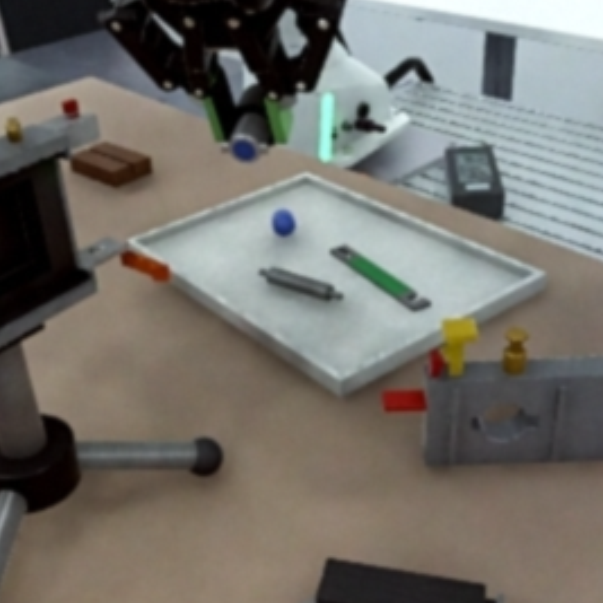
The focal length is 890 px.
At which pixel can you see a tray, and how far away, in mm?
(482,285), 611 mm

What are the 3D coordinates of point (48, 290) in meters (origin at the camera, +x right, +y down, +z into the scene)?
(-0.114, -0.005, 0.394)

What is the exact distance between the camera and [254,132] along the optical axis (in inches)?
21.76

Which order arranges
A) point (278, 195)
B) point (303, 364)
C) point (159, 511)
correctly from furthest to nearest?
point (278, 195) > point (303, 364) > point (159, 511)

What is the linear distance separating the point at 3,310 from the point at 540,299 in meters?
0.363

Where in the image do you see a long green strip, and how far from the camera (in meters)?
(394, 290), 0.603 meters

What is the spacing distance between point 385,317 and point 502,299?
0.248 ft

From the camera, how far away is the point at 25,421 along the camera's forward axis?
1.306 ft

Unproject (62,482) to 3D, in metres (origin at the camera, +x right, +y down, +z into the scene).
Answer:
(-0.112, 0.085, 0.409)

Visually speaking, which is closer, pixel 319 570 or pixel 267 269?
pixel 319 570

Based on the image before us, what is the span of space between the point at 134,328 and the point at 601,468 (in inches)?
11.95

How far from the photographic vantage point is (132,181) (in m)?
0.813

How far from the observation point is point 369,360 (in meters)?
0.527

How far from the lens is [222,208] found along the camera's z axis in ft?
2.377

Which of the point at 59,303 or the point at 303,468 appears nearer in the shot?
the point at 59,303

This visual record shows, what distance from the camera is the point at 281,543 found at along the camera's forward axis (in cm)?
42.0

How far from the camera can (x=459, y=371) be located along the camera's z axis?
43.8 cm

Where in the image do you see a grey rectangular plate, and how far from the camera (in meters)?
(581, 409), 0.444 meters

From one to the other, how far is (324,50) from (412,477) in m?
0.232

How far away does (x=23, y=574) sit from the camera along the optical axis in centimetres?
40.8
